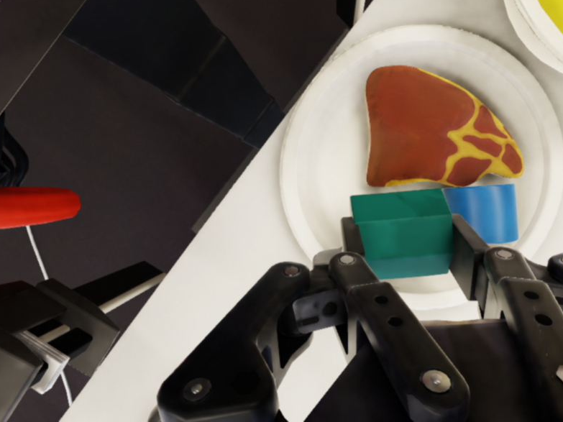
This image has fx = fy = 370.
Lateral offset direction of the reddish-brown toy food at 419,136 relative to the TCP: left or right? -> right
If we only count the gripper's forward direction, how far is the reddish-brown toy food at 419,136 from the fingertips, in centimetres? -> about 3.8 cm
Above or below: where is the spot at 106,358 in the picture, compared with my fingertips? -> below
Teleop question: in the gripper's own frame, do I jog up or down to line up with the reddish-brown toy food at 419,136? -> up
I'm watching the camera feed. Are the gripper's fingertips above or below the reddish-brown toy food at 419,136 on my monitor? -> below
